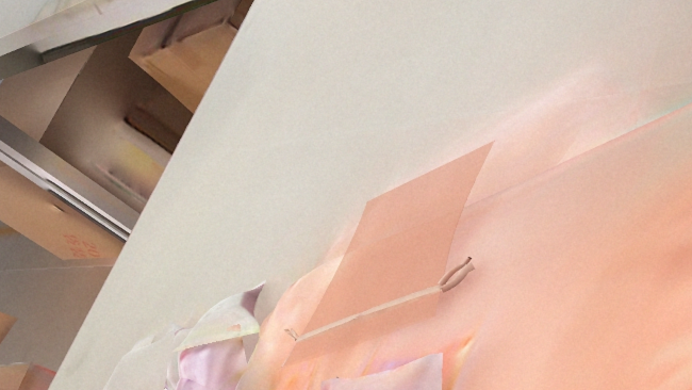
How far is the spot at pixel (165,220) from me, looking through this camera? -> Around 610 mm.
whether the spot at pixel (573,346) is farther from the viewer than the spot at pixel (367,140) -> No.
Work out how far the spot at pixel (406,57) is from the camera's viewpoint. -> Around 530 mm.
What is the range offset of the spot at pixel (50,389) behind the spot at pixel (631,208)? -> Around 271 mm.
